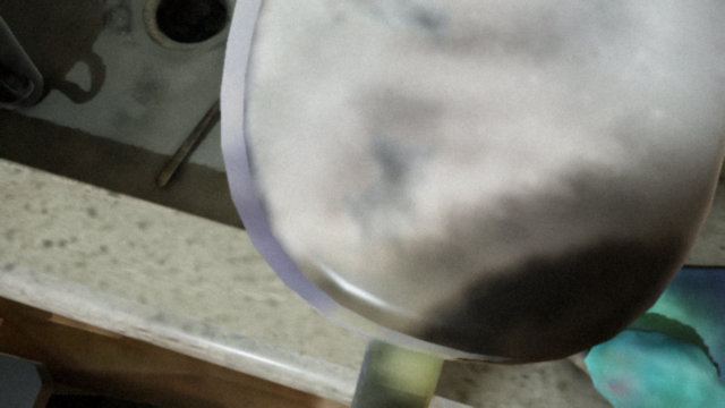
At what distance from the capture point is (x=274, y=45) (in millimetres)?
155

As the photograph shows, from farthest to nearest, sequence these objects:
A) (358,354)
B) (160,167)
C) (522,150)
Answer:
1. (160,167)
2. (358,354)
3. (522,150)

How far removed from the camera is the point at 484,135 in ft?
0.47

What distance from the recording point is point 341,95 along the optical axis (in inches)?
5.78

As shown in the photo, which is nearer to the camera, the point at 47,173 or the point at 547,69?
the point at 547,69

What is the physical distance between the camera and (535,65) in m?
0.15

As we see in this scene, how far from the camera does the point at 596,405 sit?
37.0cm

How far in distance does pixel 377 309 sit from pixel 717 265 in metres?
0.37

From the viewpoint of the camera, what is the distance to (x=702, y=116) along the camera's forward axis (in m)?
0.15

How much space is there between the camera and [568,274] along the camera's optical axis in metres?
0.13

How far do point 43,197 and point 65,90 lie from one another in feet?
0.86

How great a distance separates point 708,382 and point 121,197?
0.41 metres

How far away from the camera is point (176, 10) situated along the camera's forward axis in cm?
69.2

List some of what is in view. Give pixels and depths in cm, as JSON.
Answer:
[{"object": "utensil", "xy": [189, 141], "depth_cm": 59.1}]

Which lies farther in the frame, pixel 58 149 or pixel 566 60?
pixel 58 149

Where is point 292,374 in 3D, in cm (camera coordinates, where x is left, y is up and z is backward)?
(4.8, -11.7, -37.7)

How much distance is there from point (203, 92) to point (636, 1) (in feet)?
1.78

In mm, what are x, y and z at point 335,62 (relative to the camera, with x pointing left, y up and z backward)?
(7, 38, -150)
